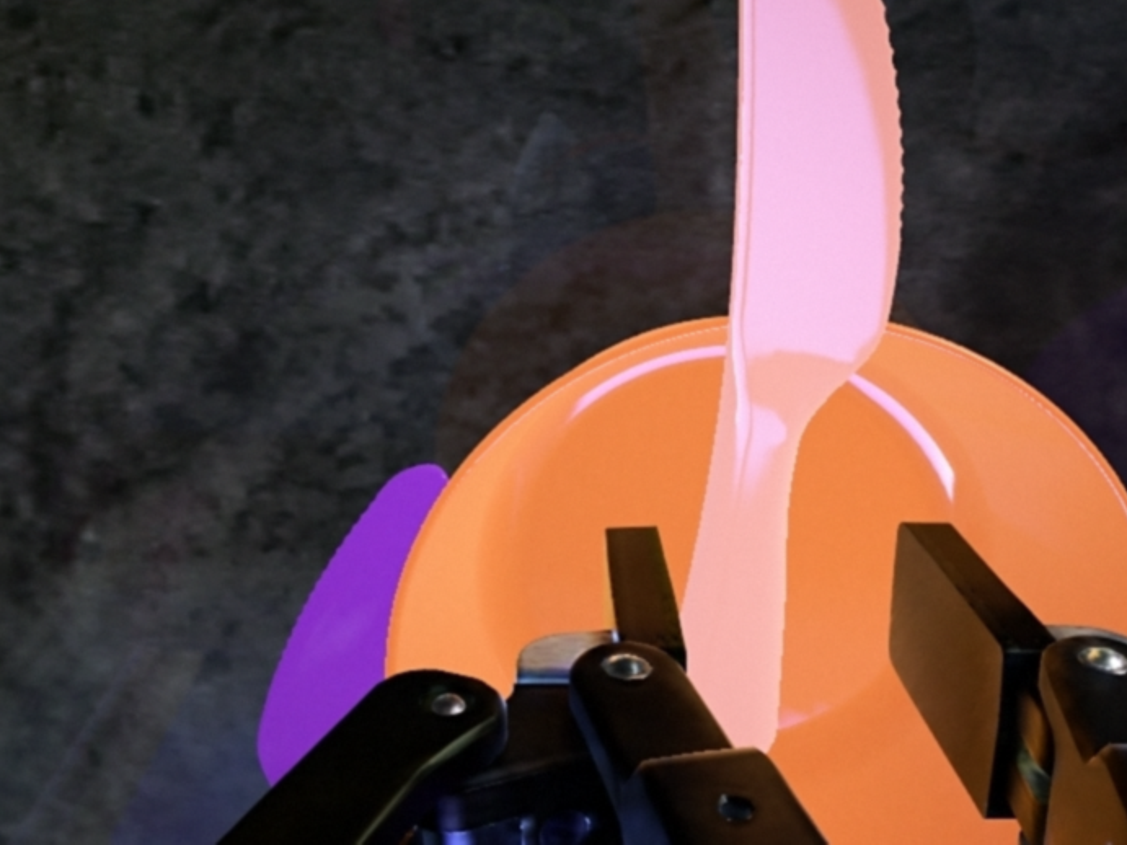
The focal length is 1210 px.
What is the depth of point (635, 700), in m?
0.12
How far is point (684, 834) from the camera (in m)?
0.09
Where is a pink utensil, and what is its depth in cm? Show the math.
Position in the image: (816, 320)
Endpoints: (729, 322), (881, 335)
Span in pixels = √((881 - 729)² + (335 - 322)²) = 153 px
Physical span ≈ 2.2 cm
Distance from the camera = focal length · physical span / span in pixels = 1210 · 2.2 / 153 = 17.4 cm
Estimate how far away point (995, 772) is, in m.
0.13
